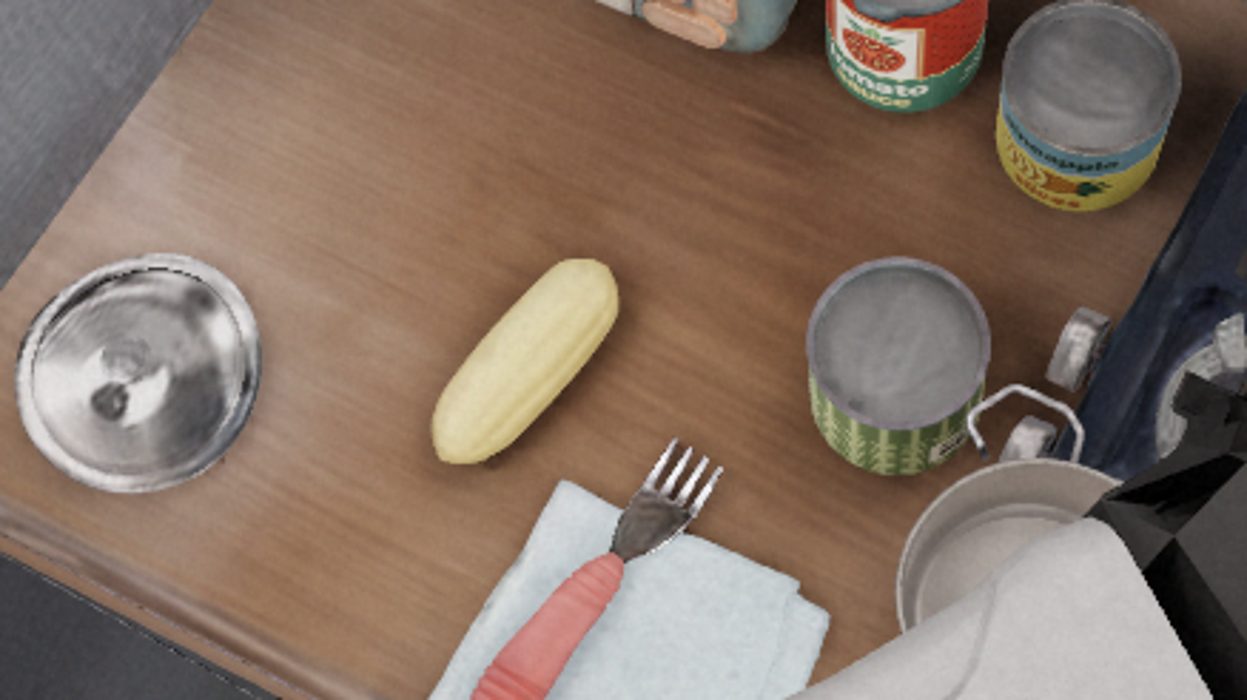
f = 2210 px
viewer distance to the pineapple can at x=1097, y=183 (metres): 0.815
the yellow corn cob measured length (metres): 0.093
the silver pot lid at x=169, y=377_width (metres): 0.094
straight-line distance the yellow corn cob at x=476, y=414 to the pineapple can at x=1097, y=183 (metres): 0.242
